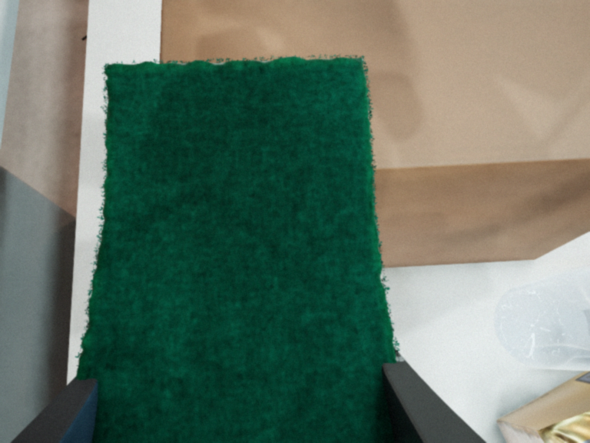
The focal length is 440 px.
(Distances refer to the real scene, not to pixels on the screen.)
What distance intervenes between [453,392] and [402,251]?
11.0 cm

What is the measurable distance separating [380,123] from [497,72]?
5.7cm

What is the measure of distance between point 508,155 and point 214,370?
14.3 cm

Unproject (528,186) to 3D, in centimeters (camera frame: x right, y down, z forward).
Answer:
(10.5, -1.6, 20.0)

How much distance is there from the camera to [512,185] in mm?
198

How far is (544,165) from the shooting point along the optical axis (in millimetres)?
180

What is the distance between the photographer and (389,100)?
0.184 meters

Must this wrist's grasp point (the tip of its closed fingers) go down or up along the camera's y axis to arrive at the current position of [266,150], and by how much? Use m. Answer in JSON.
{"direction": "up", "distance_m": 0.049}

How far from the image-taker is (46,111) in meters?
1.243

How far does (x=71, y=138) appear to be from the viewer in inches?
47.93

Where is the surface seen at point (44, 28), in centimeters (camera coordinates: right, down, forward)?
(-75.0, -57.7, 133.1)

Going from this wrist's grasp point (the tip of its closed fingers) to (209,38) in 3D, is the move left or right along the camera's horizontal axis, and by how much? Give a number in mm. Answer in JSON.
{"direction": "left", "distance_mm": 26}

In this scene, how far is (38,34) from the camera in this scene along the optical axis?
1.324 m

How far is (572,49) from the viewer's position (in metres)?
0.193

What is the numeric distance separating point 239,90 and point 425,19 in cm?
12.5

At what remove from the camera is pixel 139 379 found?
0.091 meters

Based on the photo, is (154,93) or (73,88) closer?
(154,93)

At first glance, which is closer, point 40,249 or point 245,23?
point 245,23

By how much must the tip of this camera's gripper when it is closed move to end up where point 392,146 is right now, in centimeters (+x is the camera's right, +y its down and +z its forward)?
(5.1, -6.2, 6.9)

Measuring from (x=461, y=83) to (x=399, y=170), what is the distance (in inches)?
1.91

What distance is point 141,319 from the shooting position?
9.5 cm

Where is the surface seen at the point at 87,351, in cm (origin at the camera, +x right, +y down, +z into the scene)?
(-4.3, 2.7, 9.3)

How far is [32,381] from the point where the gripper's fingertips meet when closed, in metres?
0.703

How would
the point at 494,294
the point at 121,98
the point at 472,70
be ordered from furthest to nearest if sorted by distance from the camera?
1. the point at 494,294
2. the point at 472,70
3. the point at 121,98

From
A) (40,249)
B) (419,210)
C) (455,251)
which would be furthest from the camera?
(40,249)

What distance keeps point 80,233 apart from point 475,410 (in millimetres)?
319

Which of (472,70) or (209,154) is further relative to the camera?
(472,70)
